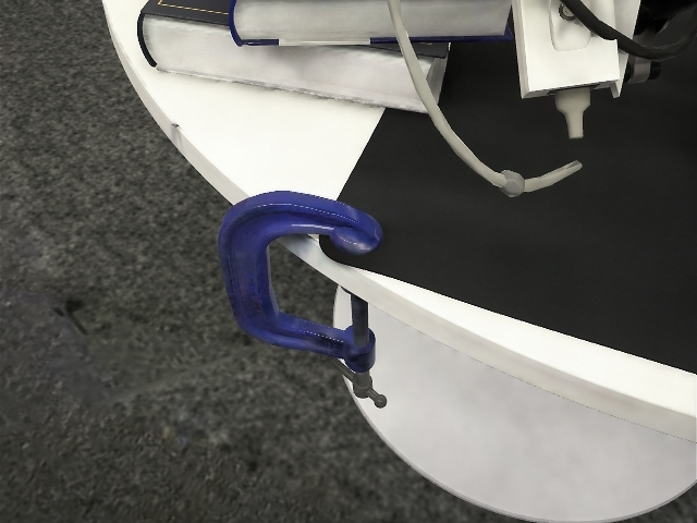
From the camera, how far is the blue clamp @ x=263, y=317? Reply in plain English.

The range from the camera to the blue clamp @ x=263, y=317 is 19.5 inches.

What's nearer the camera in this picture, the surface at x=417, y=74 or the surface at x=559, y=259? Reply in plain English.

The surface at x=417, y=74 and the surface at x=559, y=259 differ in depth, and the closer of them is the surface at x=417, y=74.

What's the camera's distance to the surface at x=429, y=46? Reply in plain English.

Along the camera's viewing axis, the surface at x=429, y=46 is 18.3 inches out.

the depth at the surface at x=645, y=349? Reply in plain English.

Relative to the camera, the surface at x=645, y=349 sits at a depth of 14.8 inches.

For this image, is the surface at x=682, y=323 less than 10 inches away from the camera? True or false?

false

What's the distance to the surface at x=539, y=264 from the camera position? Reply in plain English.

Relative to the camera, the surface at x=539, y=264 sits at a depth of 16.2 inches.

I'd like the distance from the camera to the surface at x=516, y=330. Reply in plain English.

By my estimate, the surface at x=516, y=330 is 15.1 inches from the camera.

